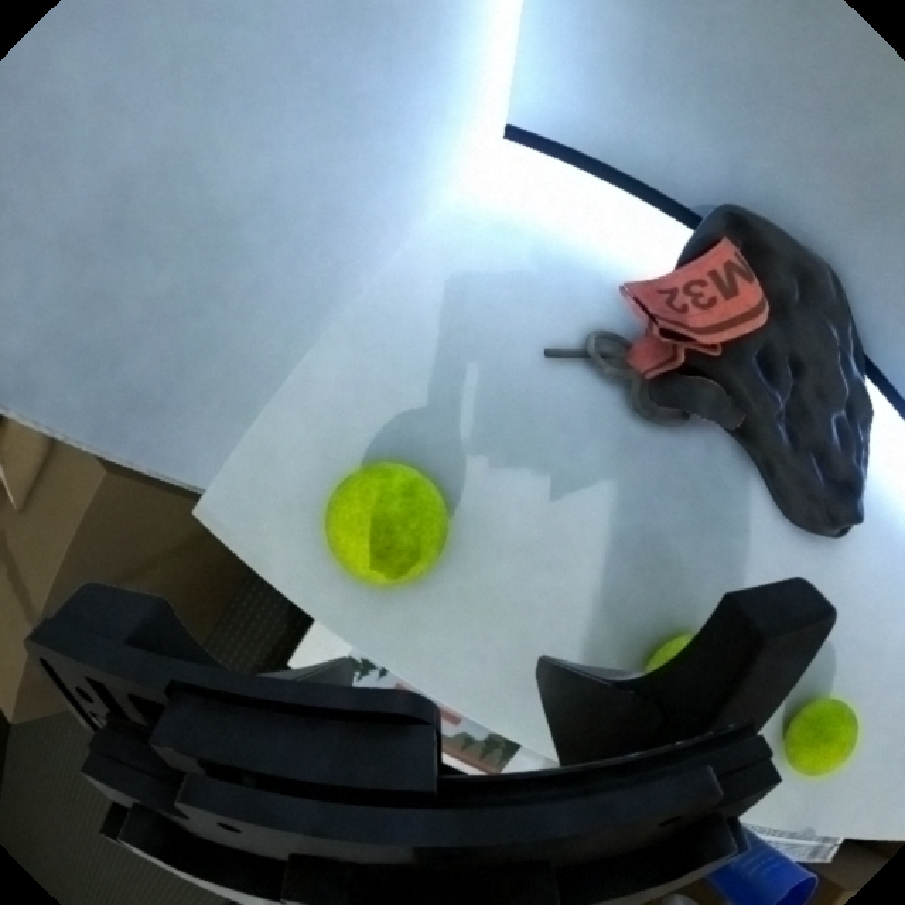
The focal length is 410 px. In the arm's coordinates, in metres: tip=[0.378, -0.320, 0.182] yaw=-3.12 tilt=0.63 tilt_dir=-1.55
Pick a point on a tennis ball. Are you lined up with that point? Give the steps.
Tennis ball: at (371, 536)
Spot straight below the gripper: (444, 630)
Offset right in the image ≈ -0.033 m
Offset up in the image ≈ 0.054 m
Image right, in the arm's axes = (cos(yaw), sin(yaw)) = (cos(-3.12), sin(-3.12)) = (-1.000, -0.022)
Image up, in the arm's axes = (-sin(yaw), cos(yaw)) = (0.022, -1.000)
Move = offset right × image right + offset up × image up = -0.033 × (-1.000, -0.022) + 0.054 × (0.022, -1.000) = (0.034, -0.053) m
Target = tip + move = (0.378, -0.320) + (0.034, -0.053) = (0.412, -0.373) m
Distance to move = √(0.034² + (-0.053)²) = 0.063 m
Lined up (within 0.02 m)? 0.063 ≥ 0.02, so no
